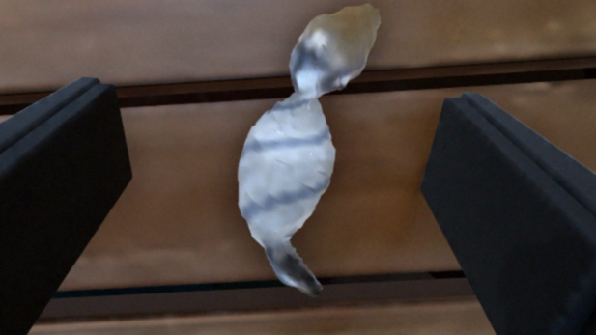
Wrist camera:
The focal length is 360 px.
Looking down the gripper's axis, the fingertips are behind the wrapped candy by 12 mm.
The lateral and vertical move bringing the gripper in line with point column 326, row 59 is 11 mm right and 12 mm up.
The left/right displacement of the wrapped candy relative to the tool tip is 3 mm right.
The lateral correction needed for point column 365, row 47 is to the right.
To aim directly at point column 365, row 47, the end effector must shift, in its own camera frame, up.
